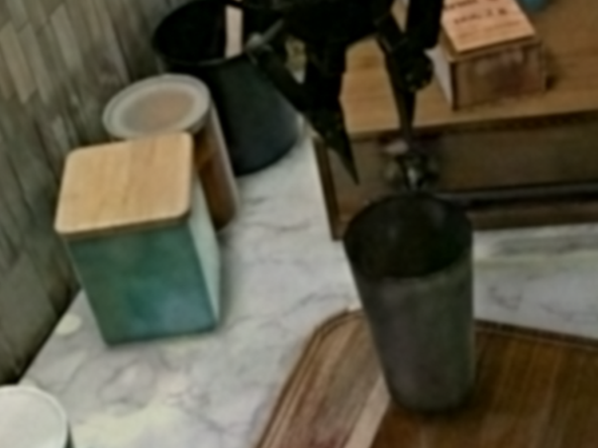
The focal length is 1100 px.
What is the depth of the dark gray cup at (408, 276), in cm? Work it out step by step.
True size ≈ 17.1 cm
Edges: (407, 194), (410, 411)
Apparent size = √((410 − 407)² + (411 − 194)²) = 217 px
Distance = focal length × true size / apparent size = 1100 × 17.1 / 217 = 86.7 cm
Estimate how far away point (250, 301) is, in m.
1.012
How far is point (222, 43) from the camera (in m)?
1.211
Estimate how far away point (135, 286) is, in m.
0.963
